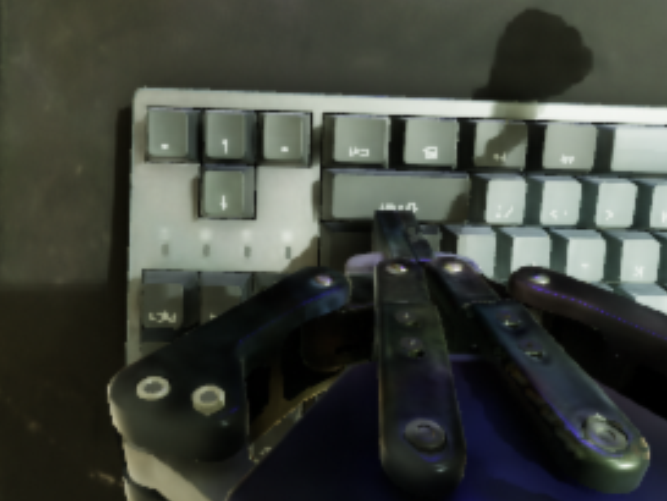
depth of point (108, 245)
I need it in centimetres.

20.0 cm

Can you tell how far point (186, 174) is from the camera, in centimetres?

18.1 cm

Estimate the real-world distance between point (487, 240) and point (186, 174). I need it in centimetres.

10.6 cm

